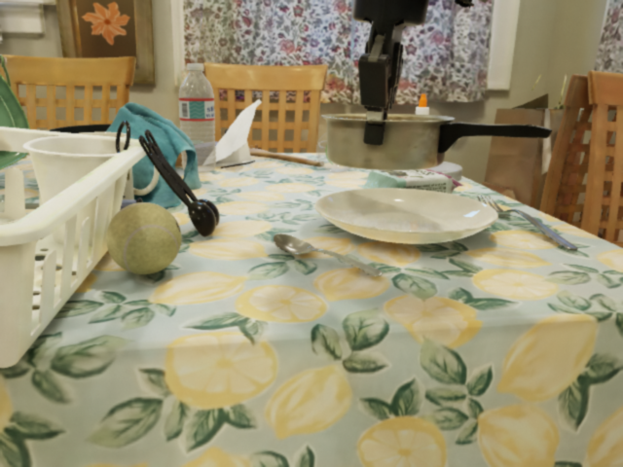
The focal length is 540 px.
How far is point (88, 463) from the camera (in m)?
0.402
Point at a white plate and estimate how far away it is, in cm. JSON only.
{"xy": [422, 211], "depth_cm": 73.0}
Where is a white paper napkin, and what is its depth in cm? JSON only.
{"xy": [227, 146], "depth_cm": 107.0}
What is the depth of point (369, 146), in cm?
60.8
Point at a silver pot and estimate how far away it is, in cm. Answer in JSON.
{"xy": [429, 143], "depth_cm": 61.5}
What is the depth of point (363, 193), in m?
0.756
